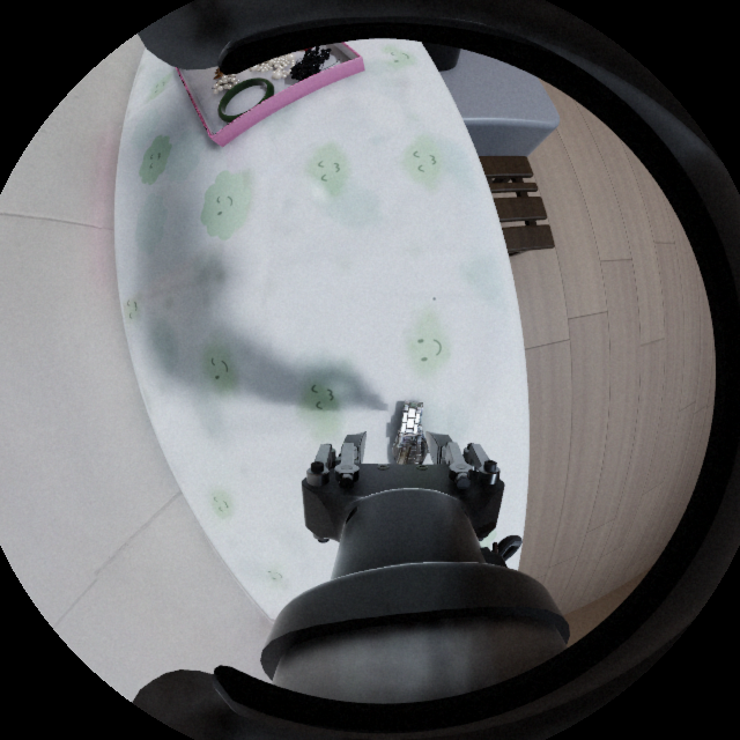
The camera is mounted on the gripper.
What's the end-effector-frame vertical offset between the gripper's line and the surface at 400,323?
=> up by 0.096 meters
Is the surface at 221,556 less than 0.3 meters away from the gripper tips or not?
=> no
The gripper tips — how far from the surface at 304,146?
=> 0.304 meters
Forward distance along the gripper's axis, fingertips to the surface at 400,323?
=> 0.039 meters
side-to-side offset of the surface at 400,323 from fingertips
=> right by 0.005 meters
